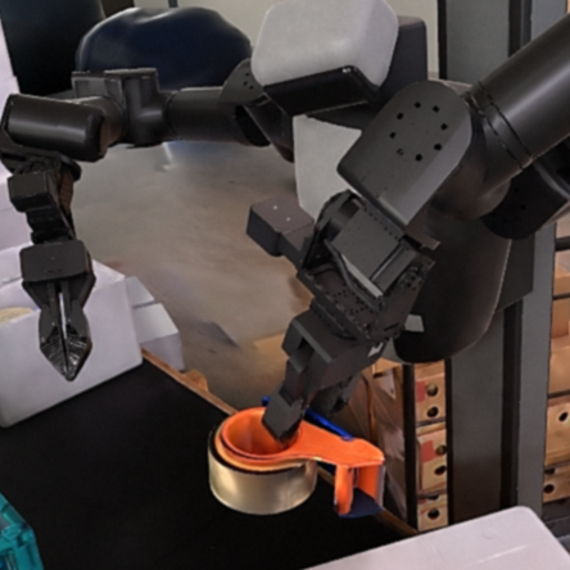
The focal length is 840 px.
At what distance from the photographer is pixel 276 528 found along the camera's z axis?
3.705ft

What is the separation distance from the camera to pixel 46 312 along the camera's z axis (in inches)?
41.59

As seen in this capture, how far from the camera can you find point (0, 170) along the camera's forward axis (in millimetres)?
2359

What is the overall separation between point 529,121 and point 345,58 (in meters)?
0.316

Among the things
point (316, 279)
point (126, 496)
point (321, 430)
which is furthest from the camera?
point (126, 496)

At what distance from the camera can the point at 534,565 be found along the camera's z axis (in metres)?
0.752

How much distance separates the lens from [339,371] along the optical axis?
2.403 feet

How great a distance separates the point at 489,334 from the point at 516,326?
0.170ft

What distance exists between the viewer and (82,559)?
1119 millimetres

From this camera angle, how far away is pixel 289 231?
2.433ft

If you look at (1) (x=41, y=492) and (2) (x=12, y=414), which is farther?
(2) (x=12, y=414)

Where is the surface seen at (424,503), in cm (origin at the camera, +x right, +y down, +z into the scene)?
(33.2, 52.3, 196.6)

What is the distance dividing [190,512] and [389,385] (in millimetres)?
812

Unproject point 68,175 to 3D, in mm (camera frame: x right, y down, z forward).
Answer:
(-283, -143, 1129)

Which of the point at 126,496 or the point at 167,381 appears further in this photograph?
the point at 167,381

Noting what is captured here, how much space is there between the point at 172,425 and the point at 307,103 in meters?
0.647

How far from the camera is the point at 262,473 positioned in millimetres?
760

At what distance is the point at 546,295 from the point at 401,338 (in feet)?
0.986

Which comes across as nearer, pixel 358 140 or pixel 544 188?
pixel 358 140

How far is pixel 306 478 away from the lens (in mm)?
784

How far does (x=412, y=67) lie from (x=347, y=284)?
14.81 inches

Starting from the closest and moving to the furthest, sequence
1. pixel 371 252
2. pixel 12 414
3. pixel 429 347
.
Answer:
pixel 371 252 < pixel 429 347 < pixel 12 414

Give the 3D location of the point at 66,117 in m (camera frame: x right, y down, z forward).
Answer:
(-0.284, -0.218, 1.126)
